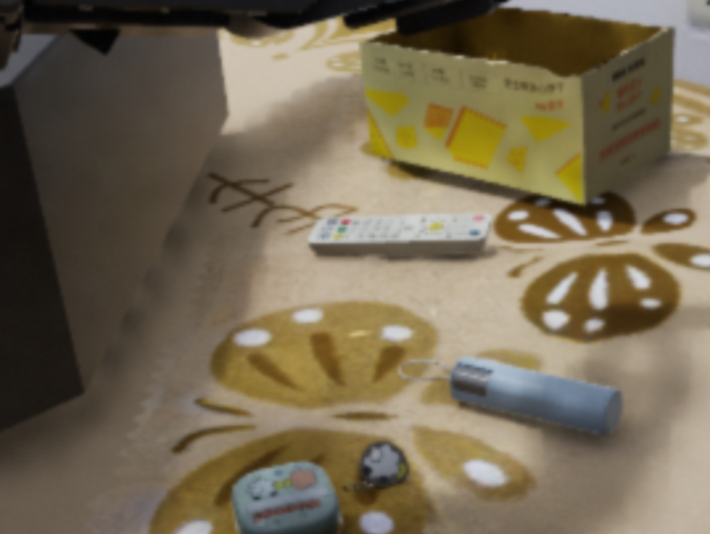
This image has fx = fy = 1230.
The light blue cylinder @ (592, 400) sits 0.751 meters from the camera.
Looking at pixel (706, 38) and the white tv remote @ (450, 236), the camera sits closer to the white tv remote @ (450, 236).
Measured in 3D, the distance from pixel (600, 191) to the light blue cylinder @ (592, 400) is 0.327 meters.
